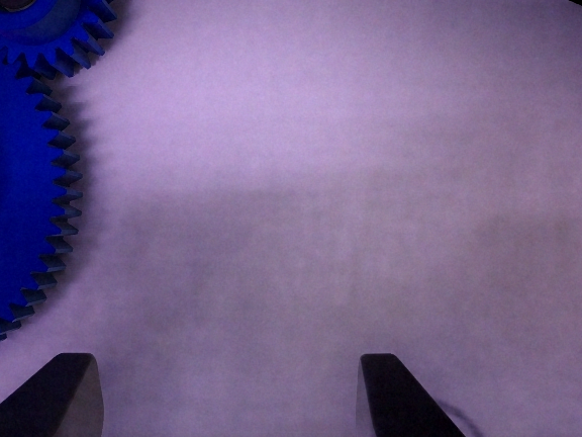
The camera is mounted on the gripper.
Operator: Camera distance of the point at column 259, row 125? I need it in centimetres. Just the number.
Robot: 13.3
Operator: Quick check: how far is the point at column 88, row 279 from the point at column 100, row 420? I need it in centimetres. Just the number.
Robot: 4.6
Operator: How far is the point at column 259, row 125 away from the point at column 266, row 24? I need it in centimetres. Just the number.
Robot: 1.8
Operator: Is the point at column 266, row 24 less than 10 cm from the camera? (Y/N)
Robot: N
